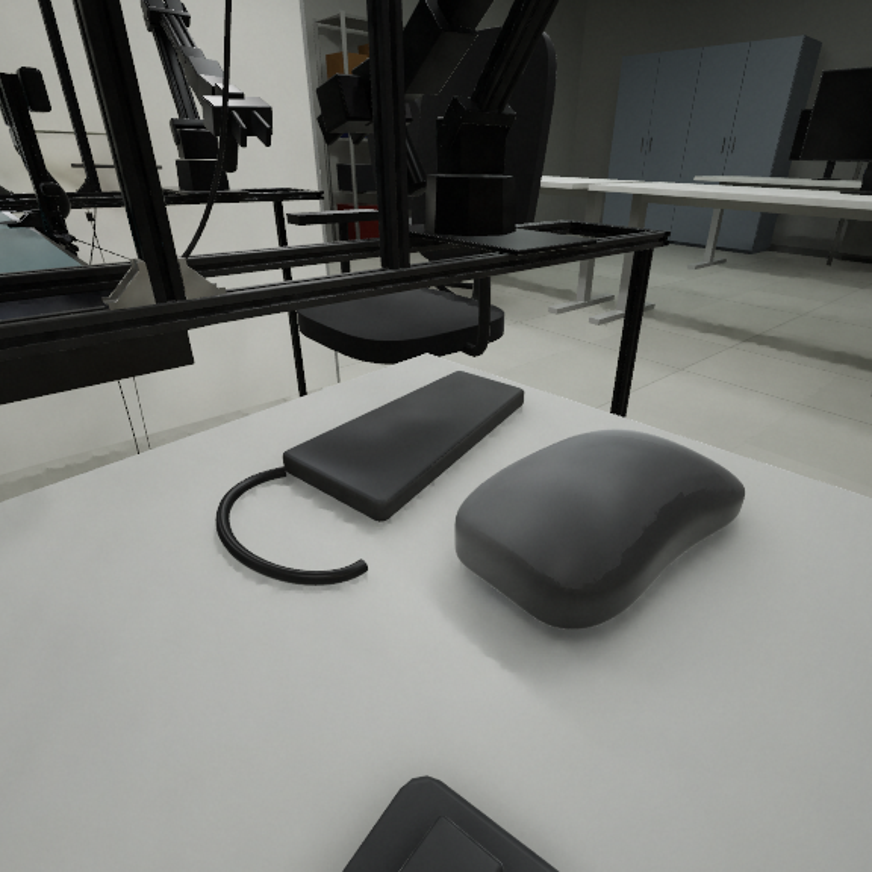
Question: i wonder if the mouse at (527, 536) is wider than 40mm
(a) No
(b) Yes
Answer: (b) Yes

Question: Guess how far the hub at (417, 423) is from the lens.
(a) 503mm
(b) 273mm
(c) 928mm
Answer: (b) 273mm

Question: camera to the mouse at (527, 536) distance pls
(a) 315mm
(b) 163mm
Answer: (b) 163mm

